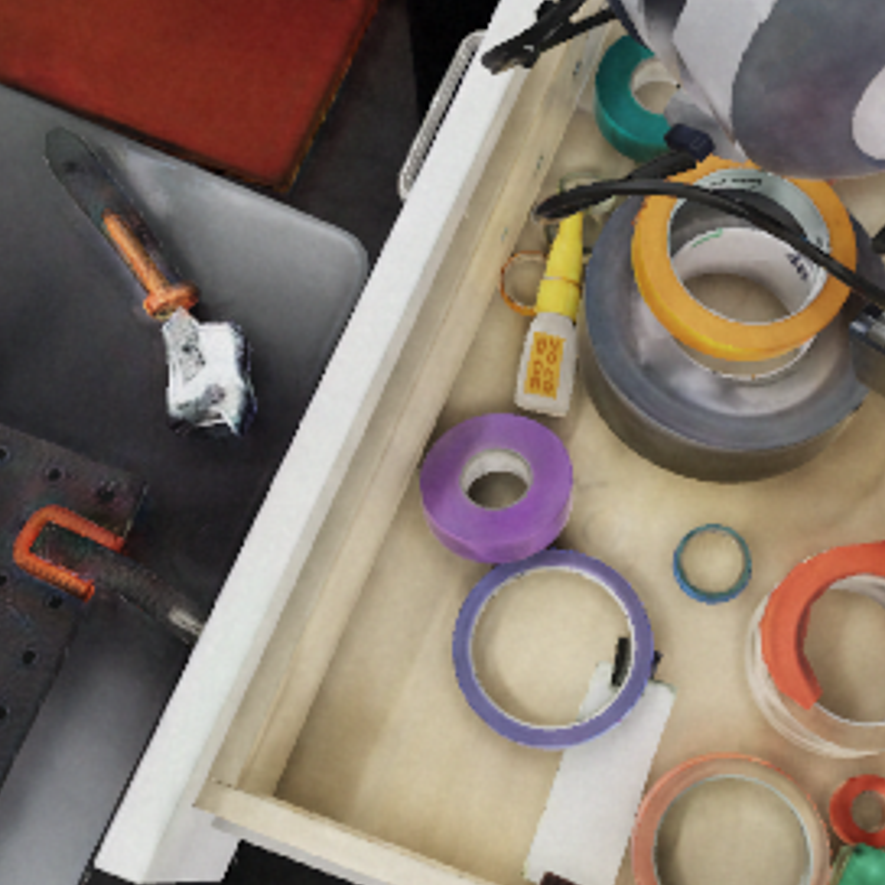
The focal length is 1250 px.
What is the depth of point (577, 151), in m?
0.661
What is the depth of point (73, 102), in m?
1.381
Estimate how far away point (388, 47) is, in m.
1.482
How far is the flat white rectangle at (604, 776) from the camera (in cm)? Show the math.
True span ≈ 4.1 cm
Opposite edges: (560, 762), (643, 789)
Span in pixels = sqrt((643 - 560)^2 + (789 - 762)^2) = 87 px
Depth = focal length * true span / span in pixels = 1250 * 4.1 / 87 = 58.9 cm
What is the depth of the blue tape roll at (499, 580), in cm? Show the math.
True span ≈ 9.3 cm
Opposite edges: (452, 649), (653, 649)
Span in pixels = 653 - 452 = 201 px
Depth = focal length * true span / span in pixels = 1250 * 9.3 / 201 = 57.8 cm
